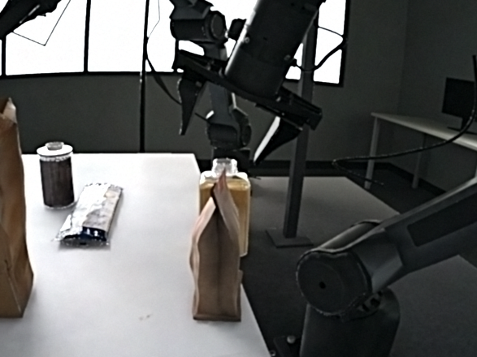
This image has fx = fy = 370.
the brown packet seen at (x=210, y=279) aperture needed: 5.7 cm.
more distant of the dark can seen at (x=58, y=190) / the brown packet seen at (x=210, y=279): The dark can.
estimated 3D distance, the dark can seen at (x=58, y=190) to the brown packet seen at (x=210, y=279): 44.7 cm.
